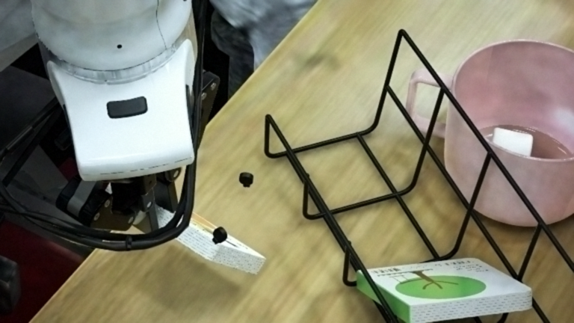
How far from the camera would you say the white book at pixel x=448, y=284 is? approx. 1.24 m
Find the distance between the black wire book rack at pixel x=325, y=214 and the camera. approx. 1.34 m
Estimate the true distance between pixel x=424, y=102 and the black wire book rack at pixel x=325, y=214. approx. 0.15 m
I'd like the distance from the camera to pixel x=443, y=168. approx. 1.32 m
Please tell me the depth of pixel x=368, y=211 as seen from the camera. approx. 1.36 m
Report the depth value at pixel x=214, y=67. approx. 2.49 m
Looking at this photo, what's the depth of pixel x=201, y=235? approx. 1.19 m
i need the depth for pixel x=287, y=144 approx. 1.32 m
